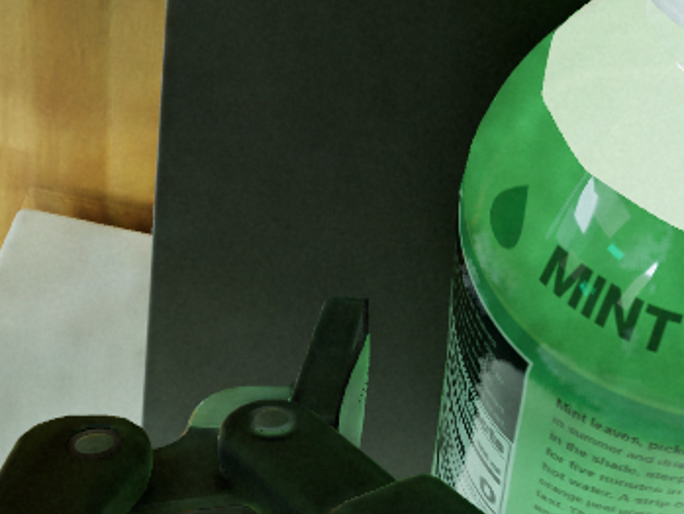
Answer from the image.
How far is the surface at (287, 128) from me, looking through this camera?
about 17.3 cm
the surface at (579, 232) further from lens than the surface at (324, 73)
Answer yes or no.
no
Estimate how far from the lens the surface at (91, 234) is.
about 86.7 cm
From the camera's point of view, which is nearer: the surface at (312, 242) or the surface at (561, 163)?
the surface at (561, 163)
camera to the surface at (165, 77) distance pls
about 16.7 cm
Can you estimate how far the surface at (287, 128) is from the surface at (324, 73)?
about 1.5 cm
